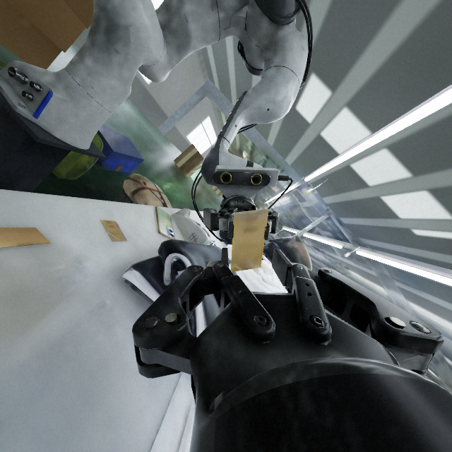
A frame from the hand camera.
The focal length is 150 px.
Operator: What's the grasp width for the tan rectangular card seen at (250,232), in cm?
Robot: 3.8 cm
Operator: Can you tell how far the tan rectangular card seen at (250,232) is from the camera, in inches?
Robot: 6.9 in
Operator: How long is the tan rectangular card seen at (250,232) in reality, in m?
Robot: 0.075 m
